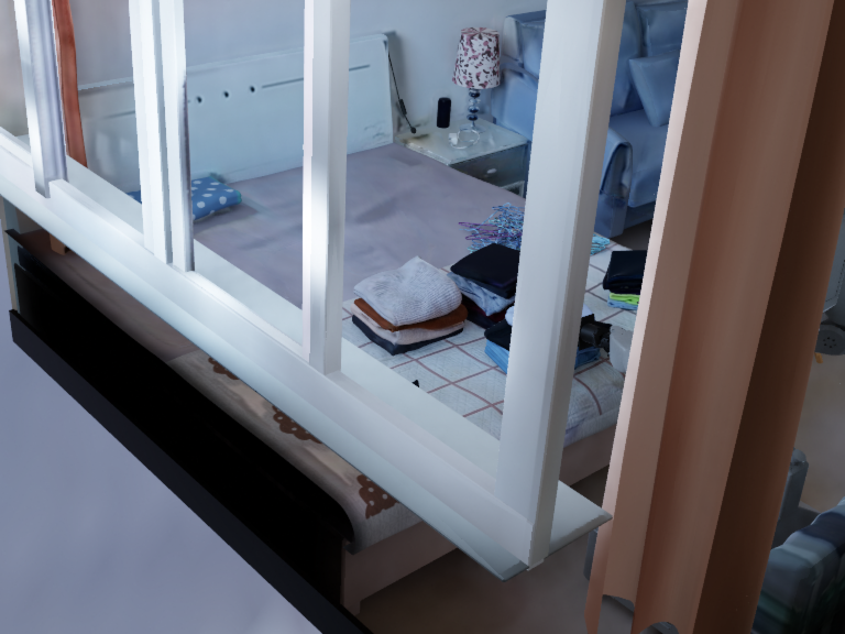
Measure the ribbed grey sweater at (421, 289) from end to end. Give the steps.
Physical size ≈ 27.9 cm
Edge pixels: (374, 310), (449, 277)
Size in pixels = √((449 − 374)² + (310 − 277)²) = 82 px
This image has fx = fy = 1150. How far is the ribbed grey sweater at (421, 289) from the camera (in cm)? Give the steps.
Distance = focal length × physical size / size in pixels = 1150 × 27.9 / 82 = 391.3 cm
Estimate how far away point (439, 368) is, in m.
3.65
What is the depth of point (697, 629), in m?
2.23
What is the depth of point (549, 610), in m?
3.45
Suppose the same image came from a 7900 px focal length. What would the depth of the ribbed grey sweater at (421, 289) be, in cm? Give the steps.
Distance = focal length × physical size / size in pixels = 7900 × 27.9 / 82 = 2687.9 cm
